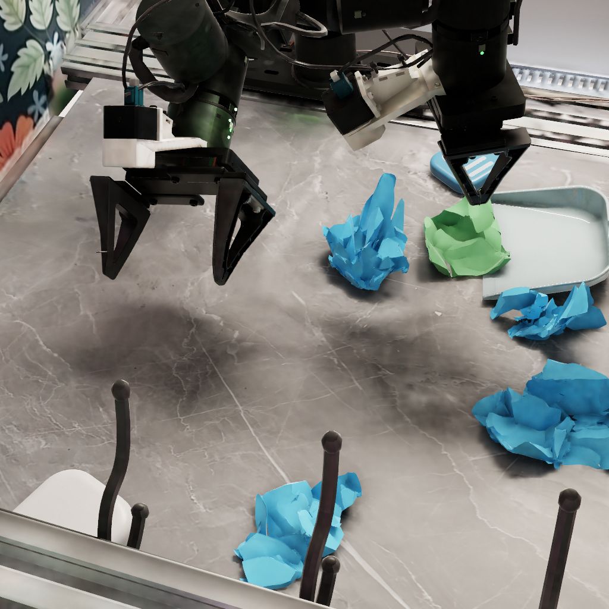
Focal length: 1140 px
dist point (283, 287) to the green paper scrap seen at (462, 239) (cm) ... 16.7
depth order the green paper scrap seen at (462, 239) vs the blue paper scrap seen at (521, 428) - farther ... green paper scrap
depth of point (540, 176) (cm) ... 107.9
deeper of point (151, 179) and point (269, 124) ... point (269, 124)
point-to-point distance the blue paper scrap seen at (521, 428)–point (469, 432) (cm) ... 4.0
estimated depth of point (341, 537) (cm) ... 82.5
